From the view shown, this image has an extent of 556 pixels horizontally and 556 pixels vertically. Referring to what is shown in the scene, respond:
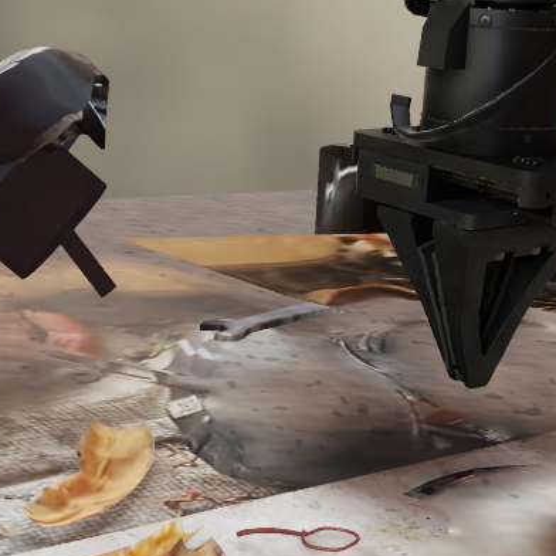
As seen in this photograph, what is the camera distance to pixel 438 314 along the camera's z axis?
0.466m

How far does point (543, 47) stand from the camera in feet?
1.385

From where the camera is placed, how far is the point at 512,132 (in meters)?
0.429

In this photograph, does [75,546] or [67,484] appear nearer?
[75,546]

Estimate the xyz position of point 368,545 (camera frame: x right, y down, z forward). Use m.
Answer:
(0.029, 0.086, 0.371)

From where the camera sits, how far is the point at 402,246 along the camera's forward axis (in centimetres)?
46.5

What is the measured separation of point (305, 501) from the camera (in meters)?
0.399

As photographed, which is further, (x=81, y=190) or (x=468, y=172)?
(x=81, y=190)

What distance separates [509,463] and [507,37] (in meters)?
0.163

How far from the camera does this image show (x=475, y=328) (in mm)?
465

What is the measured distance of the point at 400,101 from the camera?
0.448 m

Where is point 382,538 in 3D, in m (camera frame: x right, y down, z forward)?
(0.034, 0.085, 0.376)

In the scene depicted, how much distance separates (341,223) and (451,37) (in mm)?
428

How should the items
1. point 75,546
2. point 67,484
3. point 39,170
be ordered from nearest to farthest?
1. point 75,546
2. point 67,484
3. point 39,170

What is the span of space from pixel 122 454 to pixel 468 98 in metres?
0.190

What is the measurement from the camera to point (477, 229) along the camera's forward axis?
42.8cm

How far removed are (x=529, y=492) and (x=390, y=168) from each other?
0.137 meters
